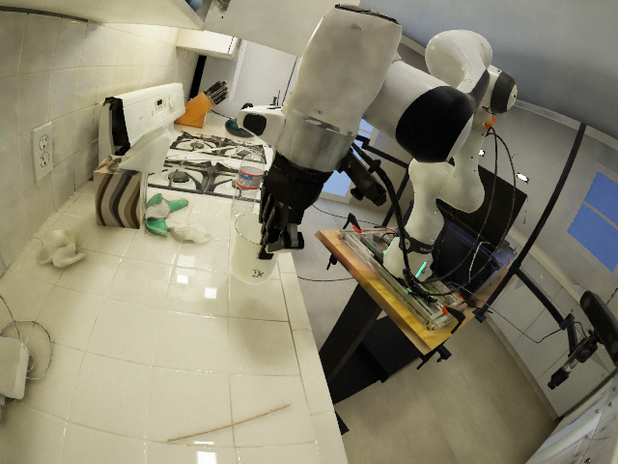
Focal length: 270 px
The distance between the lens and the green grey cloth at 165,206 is 600 millimeters.
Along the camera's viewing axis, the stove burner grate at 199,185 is 767 millimeters out.
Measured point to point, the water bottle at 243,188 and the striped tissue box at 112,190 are 322 millimeters apart.
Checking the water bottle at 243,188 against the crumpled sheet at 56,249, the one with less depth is the crumpled sheet.
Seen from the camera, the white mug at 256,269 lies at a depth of 419 millimeters.
